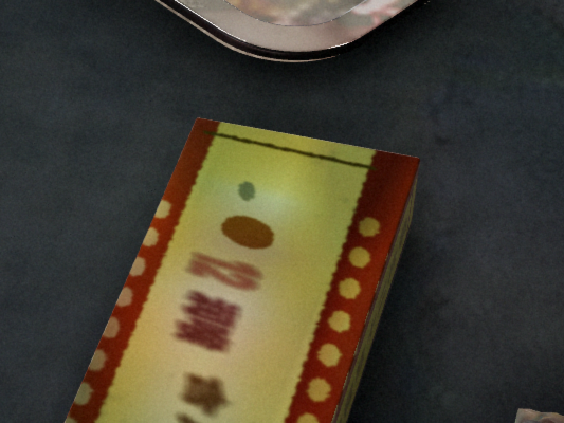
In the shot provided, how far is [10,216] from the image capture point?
0.470 m

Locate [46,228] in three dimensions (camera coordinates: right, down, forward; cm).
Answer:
(-5.8, 0.4, 46.7)

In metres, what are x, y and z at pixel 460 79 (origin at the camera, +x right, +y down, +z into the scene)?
(0.049, -0.036, 0.518)

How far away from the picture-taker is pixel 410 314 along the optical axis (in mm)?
453

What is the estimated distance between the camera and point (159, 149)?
0.491 meters

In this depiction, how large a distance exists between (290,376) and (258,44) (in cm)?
12.6

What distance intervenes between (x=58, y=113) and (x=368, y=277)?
11.3cm

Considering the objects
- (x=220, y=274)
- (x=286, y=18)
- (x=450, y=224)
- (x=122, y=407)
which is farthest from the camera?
(x=286, y=18)

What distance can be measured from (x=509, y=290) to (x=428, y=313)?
2.2 centimetres

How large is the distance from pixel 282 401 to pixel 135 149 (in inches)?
4.45

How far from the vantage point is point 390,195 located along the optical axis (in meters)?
0.447

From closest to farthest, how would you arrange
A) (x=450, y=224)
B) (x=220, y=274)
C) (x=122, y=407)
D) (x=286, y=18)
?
(x=122, y=407)
(x=220, y=274)
(x=450, y=224)
(x=286, y=18)

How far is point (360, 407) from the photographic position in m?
0.432

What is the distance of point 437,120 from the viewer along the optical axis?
0.505m

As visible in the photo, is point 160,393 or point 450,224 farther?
point 450,224

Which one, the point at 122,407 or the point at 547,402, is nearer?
the point at 122,407

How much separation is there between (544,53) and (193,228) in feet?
0.460

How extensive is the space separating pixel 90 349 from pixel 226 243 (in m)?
0.041

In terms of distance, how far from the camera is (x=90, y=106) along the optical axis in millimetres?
501

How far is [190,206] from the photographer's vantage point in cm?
44.0

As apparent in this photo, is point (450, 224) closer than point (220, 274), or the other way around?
point (220, 274)

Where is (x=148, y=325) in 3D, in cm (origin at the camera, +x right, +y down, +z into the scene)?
(-2.9, 2.5, 41.3)

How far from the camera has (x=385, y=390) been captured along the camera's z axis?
0.436m
